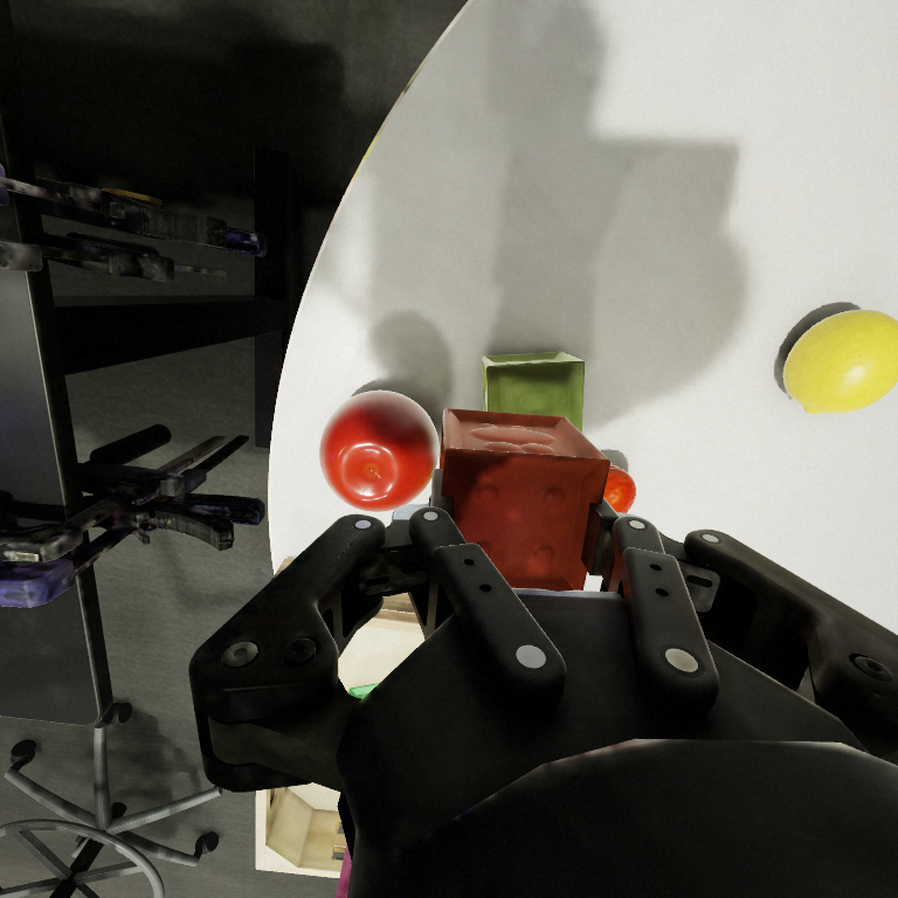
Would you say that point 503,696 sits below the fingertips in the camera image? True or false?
True

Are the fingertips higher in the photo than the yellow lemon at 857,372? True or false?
False

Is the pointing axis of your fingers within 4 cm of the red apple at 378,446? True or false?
False

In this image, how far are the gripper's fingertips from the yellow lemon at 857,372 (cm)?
22.1 cm

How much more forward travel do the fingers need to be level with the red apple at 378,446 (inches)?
2.7 in

